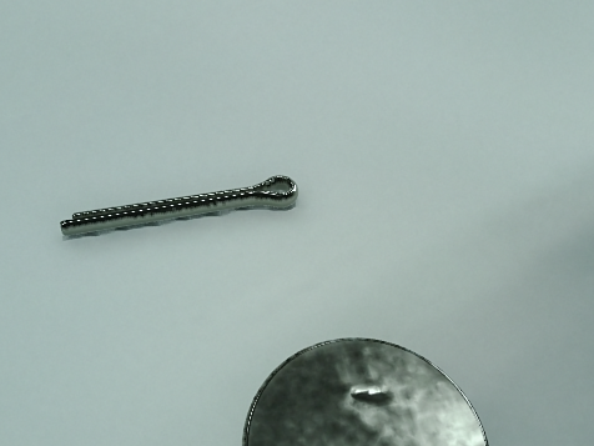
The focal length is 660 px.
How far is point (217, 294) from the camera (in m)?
0.136
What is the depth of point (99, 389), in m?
0.121
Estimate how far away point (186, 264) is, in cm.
14.0
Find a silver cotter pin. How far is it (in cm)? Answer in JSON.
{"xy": [127, 211], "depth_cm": 14.3}
